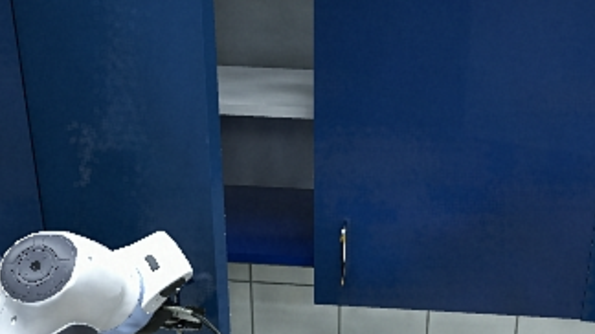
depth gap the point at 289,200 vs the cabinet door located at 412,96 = 39.4 cm.
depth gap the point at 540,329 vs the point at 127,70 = 60.0 cm.
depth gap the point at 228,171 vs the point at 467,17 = 53.2 cm.
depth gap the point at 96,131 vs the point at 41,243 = 39.2 cm.
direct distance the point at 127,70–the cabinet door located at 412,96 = 41.2 cm.
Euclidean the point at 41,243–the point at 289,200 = 83.0 cm.
